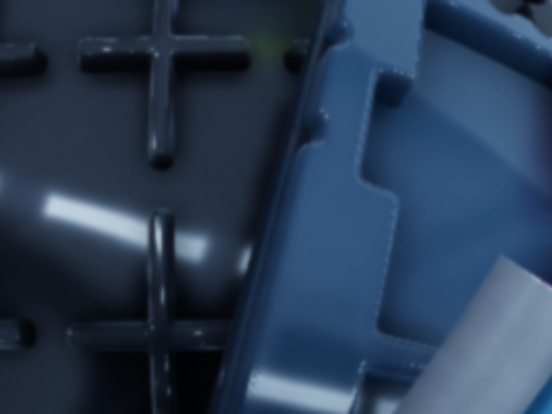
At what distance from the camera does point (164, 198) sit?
18.3 cm

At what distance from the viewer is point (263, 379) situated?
0.333ft

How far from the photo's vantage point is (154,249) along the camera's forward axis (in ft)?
0.55

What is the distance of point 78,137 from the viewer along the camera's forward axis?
0.596 feet

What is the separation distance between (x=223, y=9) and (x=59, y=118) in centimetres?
7.9

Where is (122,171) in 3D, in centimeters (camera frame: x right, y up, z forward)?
(-5.6, 1.3, 18.2)

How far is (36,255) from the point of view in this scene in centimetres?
17.2

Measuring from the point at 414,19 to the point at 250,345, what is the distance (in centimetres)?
10.1

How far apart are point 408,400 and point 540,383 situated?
0.051ft

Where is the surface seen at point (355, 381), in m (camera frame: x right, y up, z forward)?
(0.018, -0.038, 0.106)

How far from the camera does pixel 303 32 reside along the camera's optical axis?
0.20 metres

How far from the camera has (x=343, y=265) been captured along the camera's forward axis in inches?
4.43

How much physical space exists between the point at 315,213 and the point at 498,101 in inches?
3.30

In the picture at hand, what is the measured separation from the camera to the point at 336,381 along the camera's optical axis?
105mm

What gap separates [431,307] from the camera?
0.13 meters

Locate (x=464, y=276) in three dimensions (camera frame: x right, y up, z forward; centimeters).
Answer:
(5.2, -1.9, 13.4)

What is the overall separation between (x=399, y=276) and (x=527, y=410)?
8.3 centimetres
